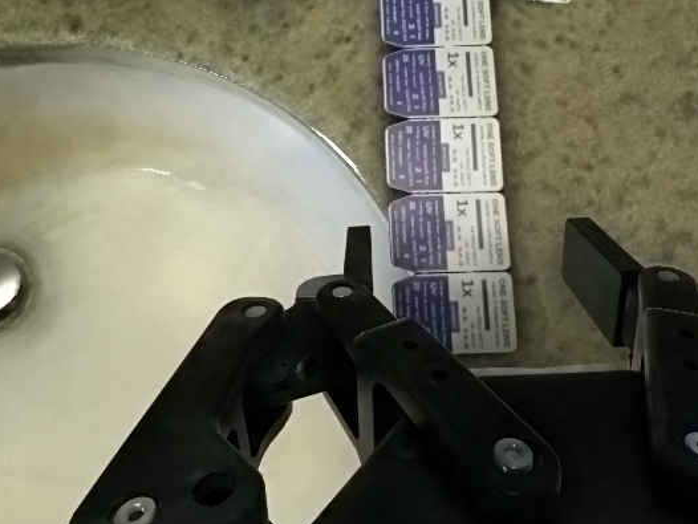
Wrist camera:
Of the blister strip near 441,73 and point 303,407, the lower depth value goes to the blister strip near 441,73.
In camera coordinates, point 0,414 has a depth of 356 mm.
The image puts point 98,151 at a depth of 335 mm.
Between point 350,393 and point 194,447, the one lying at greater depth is point 350,393.
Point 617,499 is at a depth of 76 mm.
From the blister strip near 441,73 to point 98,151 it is 237 mm.
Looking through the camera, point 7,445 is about 354 mm away.
